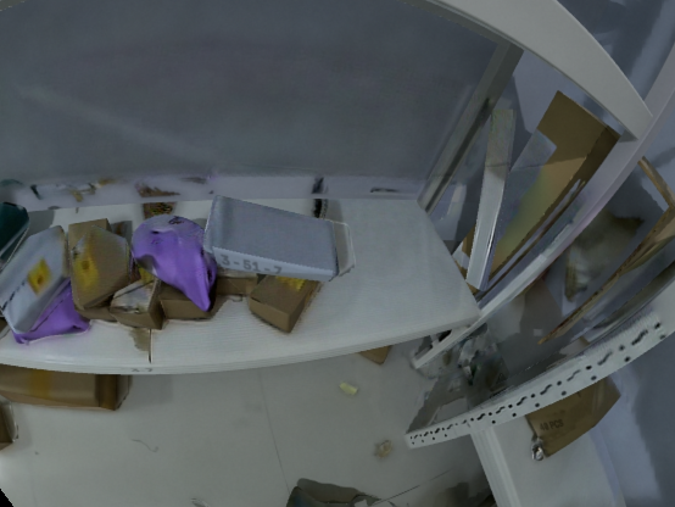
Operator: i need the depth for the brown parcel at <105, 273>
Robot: Roughly 0.378m
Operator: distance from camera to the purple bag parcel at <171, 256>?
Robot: Roughly 0.450m
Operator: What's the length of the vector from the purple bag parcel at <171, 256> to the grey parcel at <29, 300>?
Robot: Roughly 0.311m
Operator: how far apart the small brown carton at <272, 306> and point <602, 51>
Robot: Roughly 0.549m
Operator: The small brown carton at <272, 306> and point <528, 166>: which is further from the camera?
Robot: Point <528, 166>
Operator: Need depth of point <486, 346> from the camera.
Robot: Roughly 1.020m
